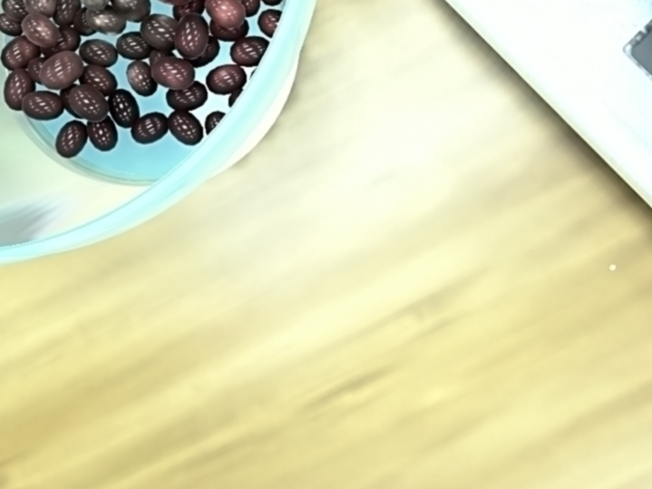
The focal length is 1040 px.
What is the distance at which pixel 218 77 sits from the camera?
0.179 m

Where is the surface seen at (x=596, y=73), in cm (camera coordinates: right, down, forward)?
(4.3, -2.7, 16.6)

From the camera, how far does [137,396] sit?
188 millimetres

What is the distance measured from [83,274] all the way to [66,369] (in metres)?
0.017

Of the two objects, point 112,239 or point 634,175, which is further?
point 112,239

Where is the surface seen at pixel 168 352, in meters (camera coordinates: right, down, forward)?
(-0.028, 0.019, 0.187)

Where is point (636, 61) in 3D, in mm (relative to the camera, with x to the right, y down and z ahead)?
(49, -29, 165)

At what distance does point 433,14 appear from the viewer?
0.601 feet

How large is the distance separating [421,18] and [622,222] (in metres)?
0.050

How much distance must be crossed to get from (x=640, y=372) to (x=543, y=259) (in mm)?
26

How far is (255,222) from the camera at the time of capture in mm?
186

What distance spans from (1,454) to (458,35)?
0.365ft

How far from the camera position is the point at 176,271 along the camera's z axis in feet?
0.613

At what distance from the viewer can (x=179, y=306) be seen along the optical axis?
18.7cm

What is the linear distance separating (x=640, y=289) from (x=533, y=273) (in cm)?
1.9

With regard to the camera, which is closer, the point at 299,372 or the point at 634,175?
the point at 634,175

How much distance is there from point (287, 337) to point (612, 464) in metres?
0.061

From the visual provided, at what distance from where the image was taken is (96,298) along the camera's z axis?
0.188m

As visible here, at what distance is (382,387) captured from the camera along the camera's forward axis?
18.5 cm

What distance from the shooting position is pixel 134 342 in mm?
188
